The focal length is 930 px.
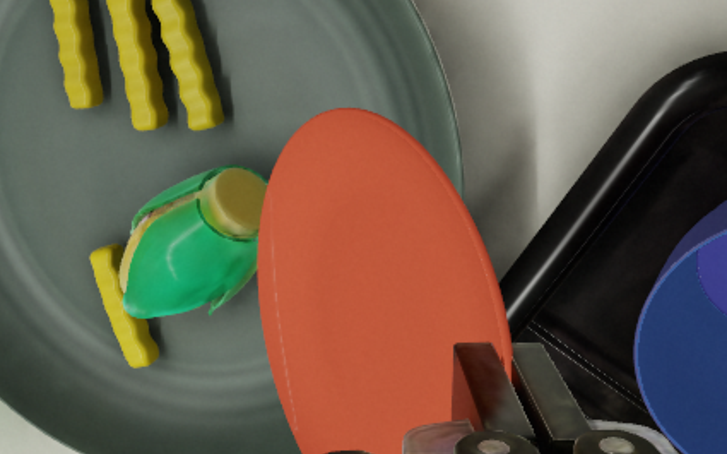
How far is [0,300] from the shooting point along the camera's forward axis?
403 mm

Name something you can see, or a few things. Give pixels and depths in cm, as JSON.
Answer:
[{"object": "green toy", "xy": [168, 264], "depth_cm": 32.2}]

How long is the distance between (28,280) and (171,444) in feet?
0.32

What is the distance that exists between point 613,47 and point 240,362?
0.616 feet

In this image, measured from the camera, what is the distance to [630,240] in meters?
0.32

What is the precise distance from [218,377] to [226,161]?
0.306ft

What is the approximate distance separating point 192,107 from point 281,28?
0.04m

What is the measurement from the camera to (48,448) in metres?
0.44

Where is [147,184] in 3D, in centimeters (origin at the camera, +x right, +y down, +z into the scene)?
(-8.6, -1.7, 37.0)

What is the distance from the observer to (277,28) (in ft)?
1.10

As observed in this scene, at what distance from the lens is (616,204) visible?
0.29 metres

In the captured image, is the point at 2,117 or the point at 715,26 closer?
the point at 715,26

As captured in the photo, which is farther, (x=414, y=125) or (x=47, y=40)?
(x=47, y=40)

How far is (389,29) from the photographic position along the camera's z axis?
1.033 ft

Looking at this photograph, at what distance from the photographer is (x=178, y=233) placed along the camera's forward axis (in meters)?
0.32

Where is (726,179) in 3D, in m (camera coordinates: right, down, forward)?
(0.116, -0.015, 0.307)

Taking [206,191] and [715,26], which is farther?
[206,191]

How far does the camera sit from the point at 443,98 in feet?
0.96
